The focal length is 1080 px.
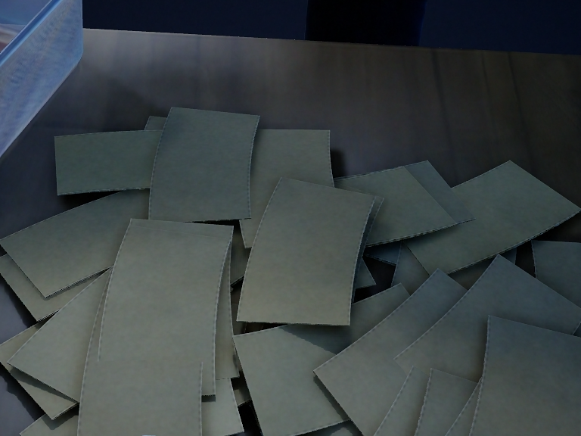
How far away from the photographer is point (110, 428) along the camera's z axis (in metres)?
0.537

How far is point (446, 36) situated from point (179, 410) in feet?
5.405

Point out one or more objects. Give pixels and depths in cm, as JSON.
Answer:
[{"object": "rectangular card", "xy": [186, 164], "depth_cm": 68.5}]

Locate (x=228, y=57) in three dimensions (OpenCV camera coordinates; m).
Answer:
(-0.045, -0.116, 0.783)

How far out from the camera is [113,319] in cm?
58.2

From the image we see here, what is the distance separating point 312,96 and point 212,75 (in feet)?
0.238

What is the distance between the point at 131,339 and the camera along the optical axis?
57.4cm

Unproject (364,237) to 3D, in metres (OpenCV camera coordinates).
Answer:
(0.044, 0.011, 0.646)

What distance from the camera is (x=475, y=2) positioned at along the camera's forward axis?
2178mm

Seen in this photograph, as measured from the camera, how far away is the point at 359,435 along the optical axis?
0.558m

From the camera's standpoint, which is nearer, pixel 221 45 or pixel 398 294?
pixel 398 294

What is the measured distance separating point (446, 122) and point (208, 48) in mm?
182

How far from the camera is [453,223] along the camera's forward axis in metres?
0.668

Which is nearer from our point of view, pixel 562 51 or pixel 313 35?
pixel 313 35

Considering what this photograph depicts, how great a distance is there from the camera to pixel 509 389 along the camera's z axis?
57.7 cm

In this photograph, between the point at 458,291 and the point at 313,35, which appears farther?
the point at 313,35

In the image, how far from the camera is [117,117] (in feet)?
2.394

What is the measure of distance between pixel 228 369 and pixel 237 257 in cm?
8.4
